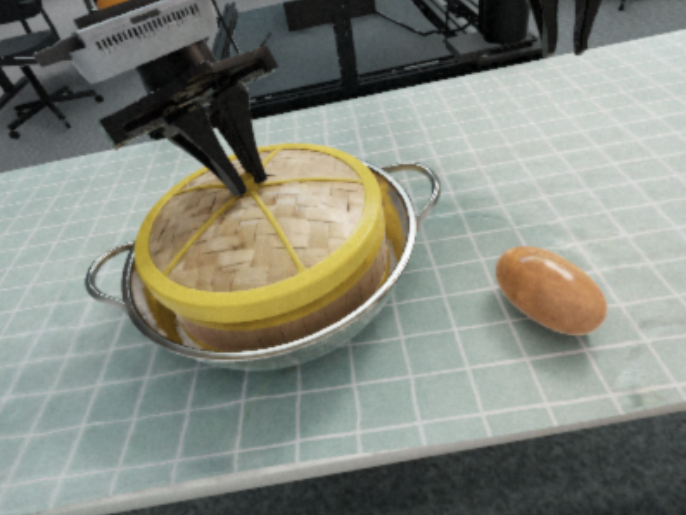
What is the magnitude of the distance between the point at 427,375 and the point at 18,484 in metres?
0.344

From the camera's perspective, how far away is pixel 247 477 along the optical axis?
319 millimetres

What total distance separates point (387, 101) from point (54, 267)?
0.548 meters

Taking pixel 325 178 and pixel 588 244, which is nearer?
pixel 325 178

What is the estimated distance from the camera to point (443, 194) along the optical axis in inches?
20.44

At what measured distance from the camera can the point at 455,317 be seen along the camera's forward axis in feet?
1.284

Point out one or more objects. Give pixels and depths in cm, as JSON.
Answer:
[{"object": "silver metal pot", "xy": [398, 213], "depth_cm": 42.9}, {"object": "bamboo lid", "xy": [254, 249], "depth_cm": 32.3}, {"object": "orange brown oval food", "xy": [539, 296], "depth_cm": 34.0}]

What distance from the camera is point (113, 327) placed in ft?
1.468

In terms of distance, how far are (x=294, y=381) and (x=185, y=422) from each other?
9.7 centimetres

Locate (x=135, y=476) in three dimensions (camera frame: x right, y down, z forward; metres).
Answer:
(-0.162, 0.171, 0.330)

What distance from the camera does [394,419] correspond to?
13.10 inches

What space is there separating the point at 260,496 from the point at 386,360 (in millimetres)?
837

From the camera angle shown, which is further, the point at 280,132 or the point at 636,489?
the point at 636,489

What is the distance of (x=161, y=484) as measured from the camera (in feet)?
1.056

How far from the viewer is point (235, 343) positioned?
0.346 meters

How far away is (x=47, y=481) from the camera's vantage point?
13.35 inches

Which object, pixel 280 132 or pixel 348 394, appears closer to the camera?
pixel 348 394

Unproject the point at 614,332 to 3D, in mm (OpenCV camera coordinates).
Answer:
(223, 63, 357)
